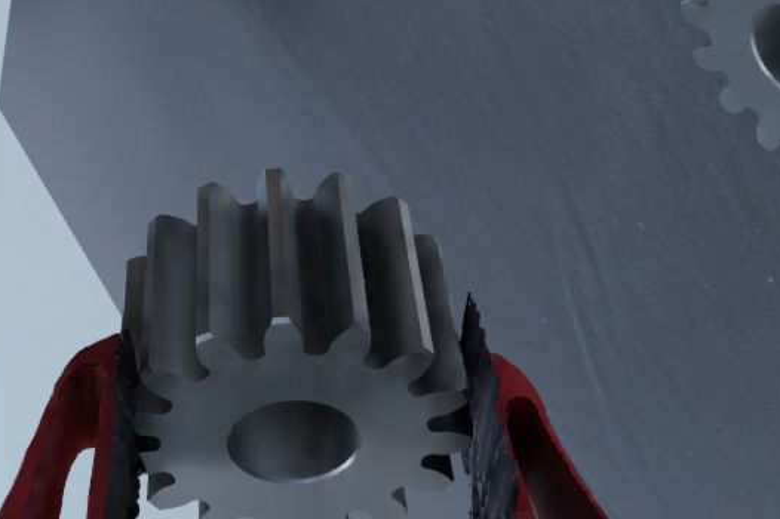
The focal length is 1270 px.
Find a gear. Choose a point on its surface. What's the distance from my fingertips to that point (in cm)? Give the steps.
Where the fingertips would meet: pixel (293, 349), depth ~ 16.0 cm
Gear: pixel (295, 321), depth ~ 13.7 cm
Forward = object depth - fingertip depth = 13.7 - 16.0 = -2.3 cm
Right of the fingertips ~ -0.1 cm
Down from the fingertips ~ -0.7 cm
Straight-line distance = sqrt(forward**2 + right**2 + down**2) = sqrt((-2.3)**2 + (-0.1)**2 + (-0.7)**2) = 2.4 cm
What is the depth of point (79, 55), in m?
0.790
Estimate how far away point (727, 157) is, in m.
0.287
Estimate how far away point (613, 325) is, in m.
0.370
